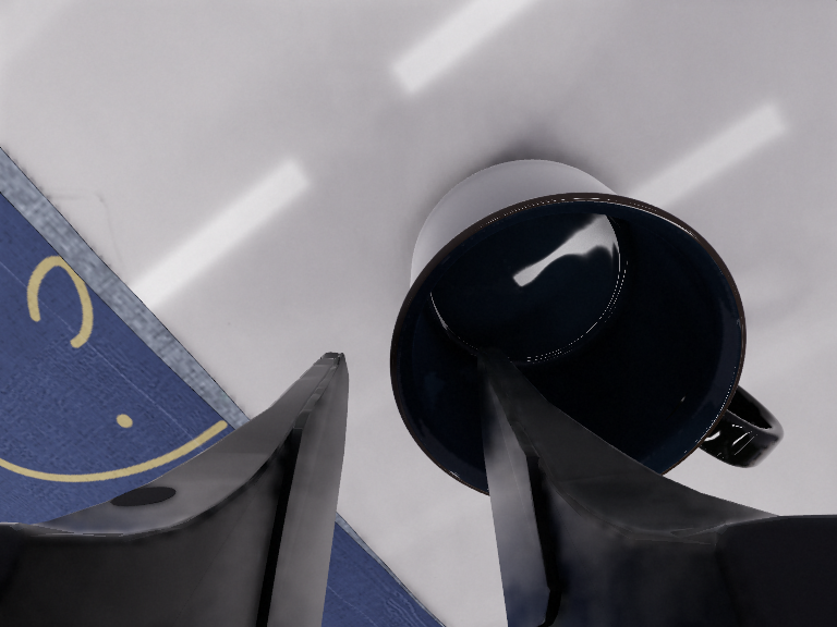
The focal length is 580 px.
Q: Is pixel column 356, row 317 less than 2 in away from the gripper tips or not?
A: no
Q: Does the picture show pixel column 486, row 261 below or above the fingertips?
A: above
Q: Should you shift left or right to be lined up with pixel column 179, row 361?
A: left
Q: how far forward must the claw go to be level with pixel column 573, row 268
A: 65 mm
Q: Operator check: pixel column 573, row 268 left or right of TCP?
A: right
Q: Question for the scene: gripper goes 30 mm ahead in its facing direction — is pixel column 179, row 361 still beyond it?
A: yes
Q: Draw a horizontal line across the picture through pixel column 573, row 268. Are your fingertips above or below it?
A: below
